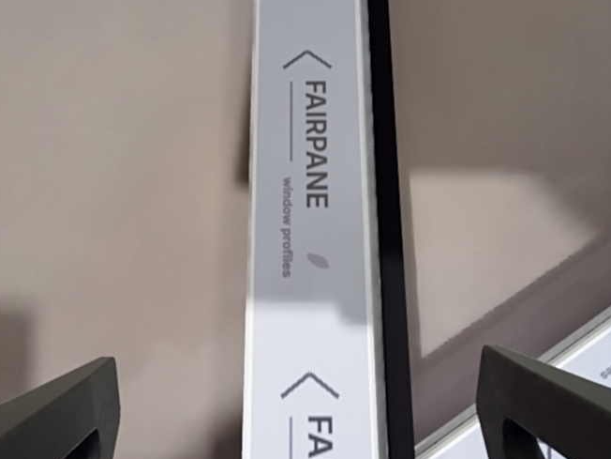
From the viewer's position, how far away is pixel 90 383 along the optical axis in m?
0.109

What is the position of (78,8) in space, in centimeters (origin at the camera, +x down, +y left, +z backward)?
(-9.1, 9.4, -27.0)

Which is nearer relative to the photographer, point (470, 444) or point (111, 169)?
point (470, 444)

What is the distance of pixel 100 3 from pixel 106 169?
0.074 metres

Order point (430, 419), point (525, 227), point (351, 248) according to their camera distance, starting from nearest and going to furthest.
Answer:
point (351, 248)
point (430, 419)
point (525, 227)

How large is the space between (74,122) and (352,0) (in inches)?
4.67

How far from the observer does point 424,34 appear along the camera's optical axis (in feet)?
0.895

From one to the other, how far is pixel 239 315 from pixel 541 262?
0.111 metres

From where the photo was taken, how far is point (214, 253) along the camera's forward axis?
0.243 m

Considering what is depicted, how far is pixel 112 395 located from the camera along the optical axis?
12.4cm

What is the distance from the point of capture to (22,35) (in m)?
0.266

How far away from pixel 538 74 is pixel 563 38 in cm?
2.1

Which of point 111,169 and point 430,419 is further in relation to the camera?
point 111,169

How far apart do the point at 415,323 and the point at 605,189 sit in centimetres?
9.0

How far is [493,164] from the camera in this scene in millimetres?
258

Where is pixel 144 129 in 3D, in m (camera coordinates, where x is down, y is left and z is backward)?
(-0.039, 0.062, -0.256)

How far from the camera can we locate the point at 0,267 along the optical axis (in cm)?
23.9

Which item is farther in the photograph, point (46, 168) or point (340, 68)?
point (46, 168)

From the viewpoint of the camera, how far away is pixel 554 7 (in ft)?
0.914

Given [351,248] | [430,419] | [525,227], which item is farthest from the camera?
[525,227]

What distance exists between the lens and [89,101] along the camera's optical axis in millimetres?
259

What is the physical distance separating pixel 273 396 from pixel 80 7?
0.187 metres

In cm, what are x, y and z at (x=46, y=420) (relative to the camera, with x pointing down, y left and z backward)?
(2.6, 3.6, -9.1)
